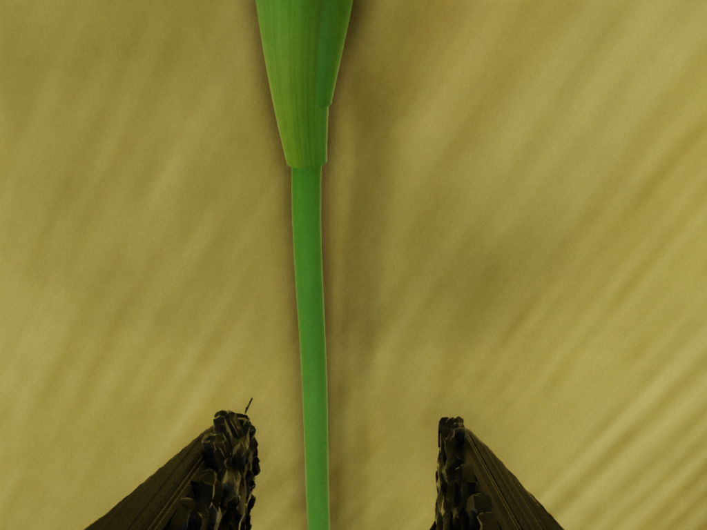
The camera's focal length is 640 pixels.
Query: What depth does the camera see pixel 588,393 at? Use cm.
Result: 13.4 centimetres.
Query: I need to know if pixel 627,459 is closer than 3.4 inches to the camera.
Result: Nope.
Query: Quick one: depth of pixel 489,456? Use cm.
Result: 8.2 centimetres.
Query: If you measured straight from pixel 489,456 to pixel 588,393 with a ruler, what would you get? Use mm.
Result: 61 millimetres.
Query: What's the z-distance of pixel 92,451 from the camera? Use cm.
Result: 14.2 centimetres.
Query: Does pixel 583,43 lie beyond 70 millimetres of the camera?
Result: Yep.
